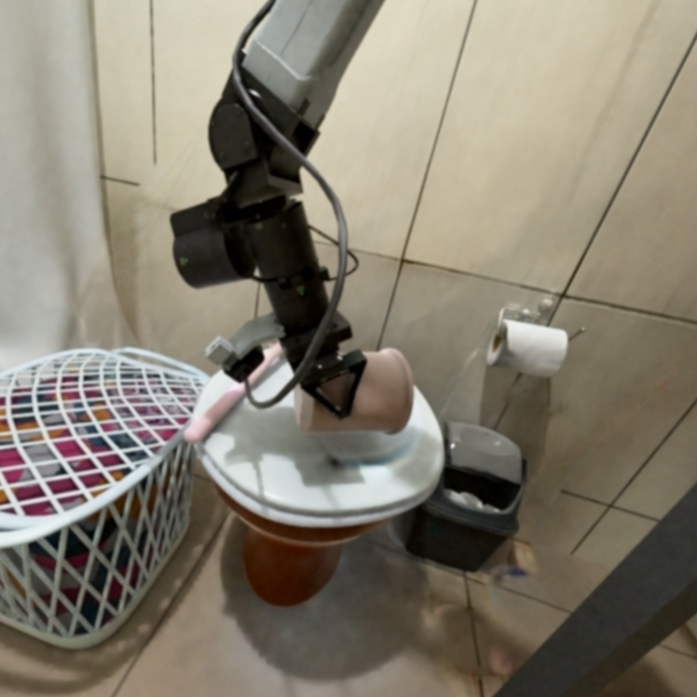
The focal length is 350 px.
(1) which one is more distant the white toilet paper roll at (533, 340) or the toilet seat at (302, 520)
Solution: The white toilet paper roll
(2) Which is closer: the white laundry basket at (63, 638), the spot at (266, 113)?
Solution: The spot at (266, 113)
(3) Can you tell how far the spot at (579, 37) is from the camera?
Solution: About 653 millimeters
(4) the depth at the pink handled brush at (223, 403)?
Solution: About 430 millimeters
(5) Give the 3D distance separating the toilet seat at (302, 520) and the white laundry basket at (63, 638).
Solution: About 467 millimeters
